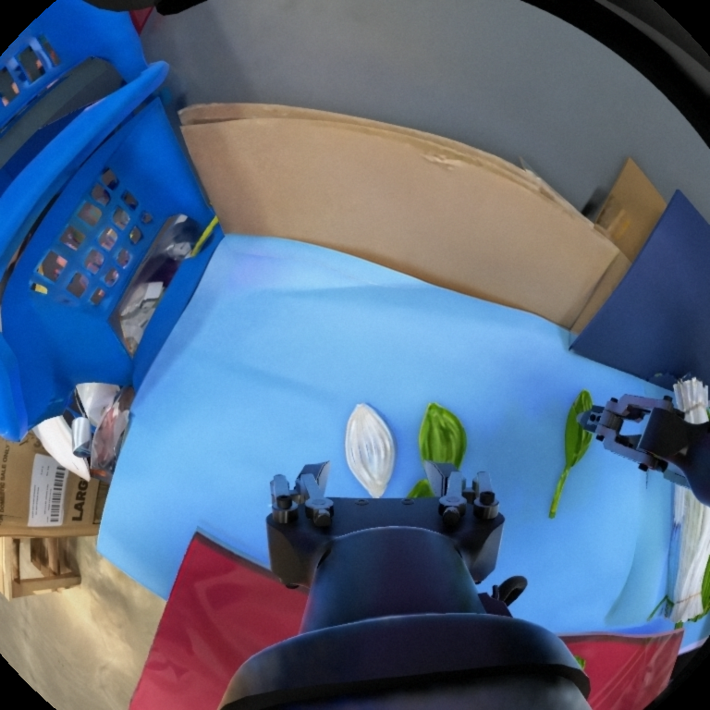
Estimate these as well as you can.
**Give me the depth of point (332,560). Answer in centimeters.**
7.4 centimeters

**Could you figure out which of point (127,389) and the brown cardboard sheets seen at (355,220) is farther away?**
Point (127,389)

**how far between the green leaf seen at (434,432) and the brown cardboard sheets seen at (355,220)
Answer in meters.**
0.208 meters

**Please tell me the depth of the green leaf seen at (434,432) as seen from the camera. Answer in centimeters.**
26.3 centimeters

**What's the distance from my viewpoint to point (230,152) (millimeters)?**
235 millimeters

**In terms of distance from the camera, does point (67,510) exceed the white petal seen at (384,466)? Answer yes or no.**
Yes

